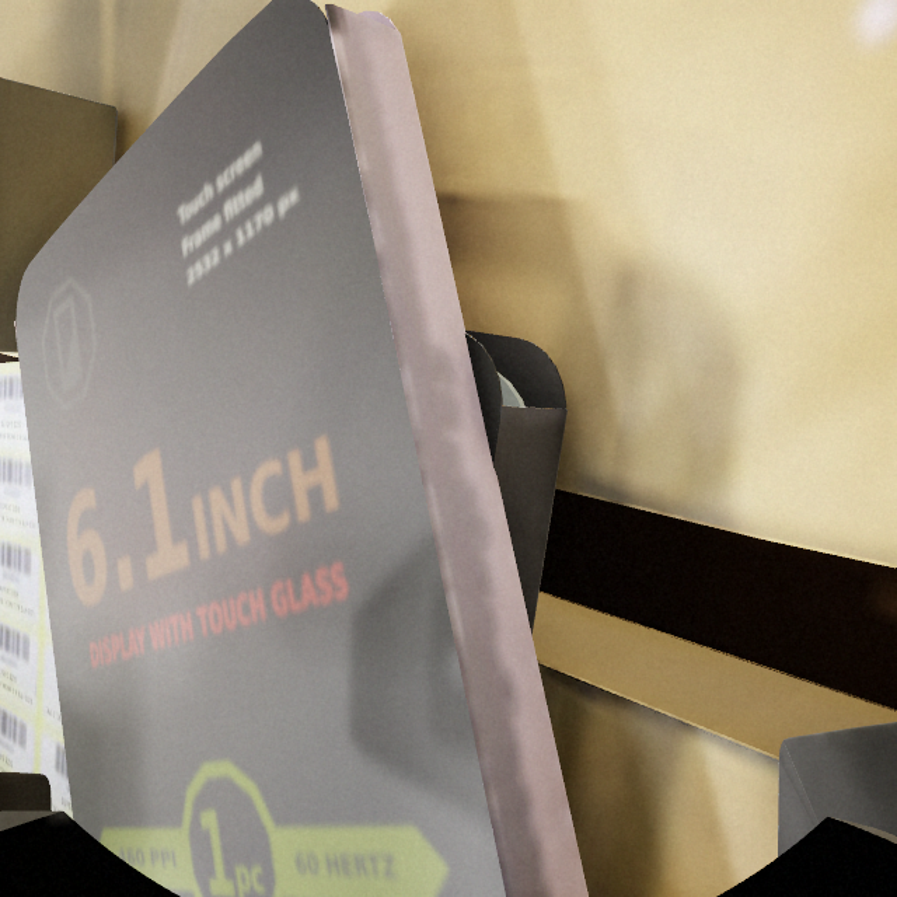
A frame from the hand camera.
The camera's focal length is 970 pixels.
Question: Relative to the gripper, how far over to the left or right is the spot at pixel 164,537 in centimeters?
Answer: left 3.6

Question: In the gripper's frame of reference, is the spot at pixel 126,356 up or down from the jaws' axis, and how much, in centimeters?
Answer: up 4.8

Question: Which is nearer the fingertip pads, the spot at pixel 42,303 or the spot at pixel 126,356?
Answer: spot at pixel 126,356

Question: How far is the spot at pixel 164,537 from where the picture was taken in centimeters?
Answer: 13.4

